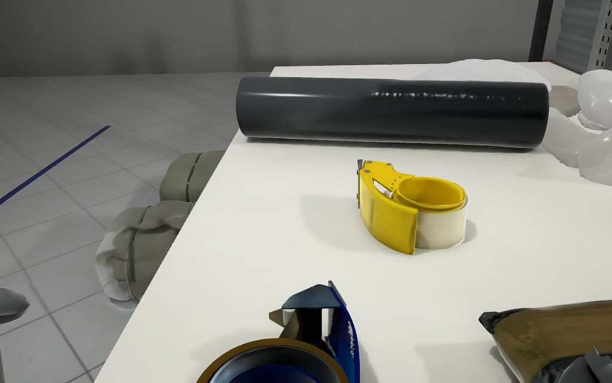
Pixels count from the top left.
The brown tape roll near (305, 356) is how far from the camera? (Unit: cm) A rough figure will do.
Approx. 31 centimetres.
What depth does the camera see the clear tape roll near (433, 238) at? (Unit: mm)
Approx. 512 millimetres.
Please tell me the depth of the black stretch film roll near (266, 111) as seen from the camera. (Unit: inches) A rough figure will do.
Approx. 32 inches.
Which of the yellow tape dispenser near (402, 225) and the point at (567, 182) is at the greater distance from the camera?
The point at (567, 182).
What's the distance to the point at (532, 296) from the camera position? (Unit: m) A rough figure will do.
Approx. 0.44 metres.
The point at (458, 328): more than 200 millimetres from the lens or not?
Yep.
